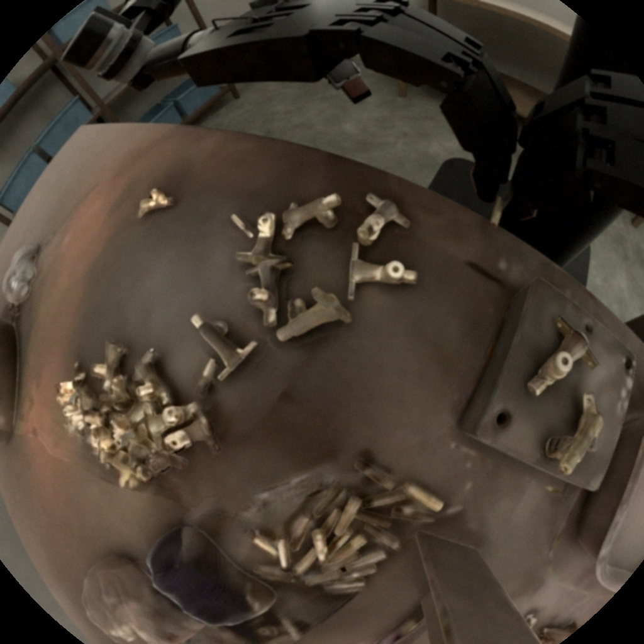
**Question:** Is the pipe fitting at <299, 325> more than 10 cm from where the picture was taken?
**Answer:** Yes.

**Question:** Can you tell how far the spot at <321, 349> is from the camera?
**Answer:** Roughly 16.6 cm.

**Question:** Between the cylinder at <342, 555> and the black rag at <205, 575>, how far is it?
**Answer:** Roughly 9.0 cm.

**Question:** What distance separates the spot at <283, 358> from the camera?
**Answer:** Roughly 16.8 cm.

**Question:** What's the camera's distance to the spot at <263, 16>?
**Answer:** Roughly 12.1 cm.

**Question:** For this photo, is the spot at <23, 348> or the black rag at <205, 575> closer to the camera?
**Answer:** The black rag at <205, 575>.

